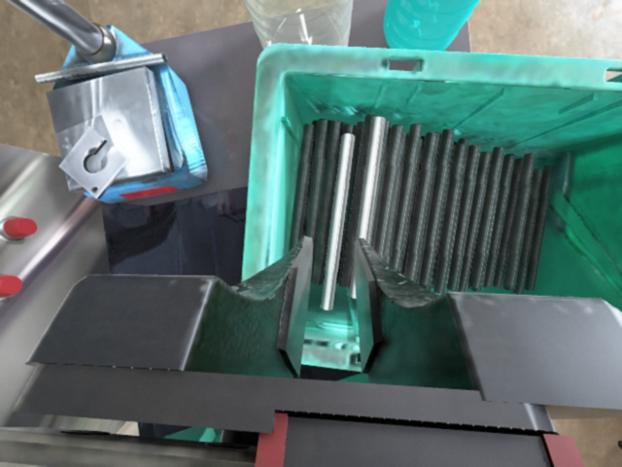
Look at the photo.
1. How far is the silver metal rod at (375, 160) from me, looking through this camera? Round it.
Depth: 20 cm.
2. The surface at (501, 100) or the silver slotted plate at (73, 162), farther from camera?
It would be the silver slotted plate at (73, 162).
3. which one closer to camera, the surface at (13, 257) or the surface at (328, 61)?
The surface at (328, 61) is in front.
4. Determine the distance from the silver slotted plate at (73, 162) to the surface at (13, 257). Round it.
I get 10 cm.
5. Quick one: depth of the blue stand at (159, 158)? Round it.
Estimated at 28 cm.
